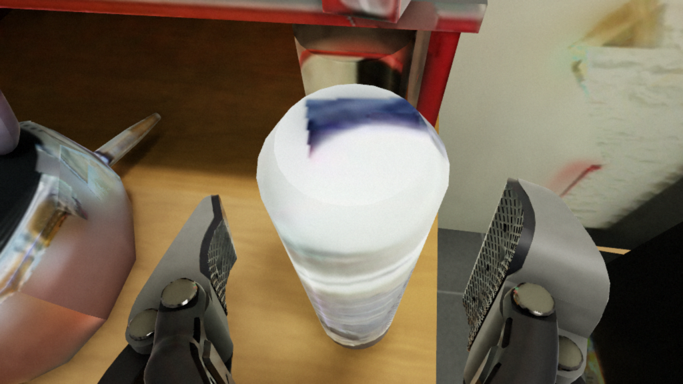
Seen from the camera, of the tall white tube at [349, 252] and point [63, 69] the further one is point [63, 69].
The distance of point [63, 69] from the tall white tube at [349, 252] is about 50.0 centimeters.
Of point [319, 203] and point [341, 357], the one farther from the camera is point [341, 357].
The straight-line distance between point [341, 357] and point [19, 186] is 23.6 centimeters.
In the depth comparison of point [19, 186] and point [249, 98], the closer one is point [19, 186].
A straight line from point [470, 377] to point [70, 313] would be 24.7 centimeters long.
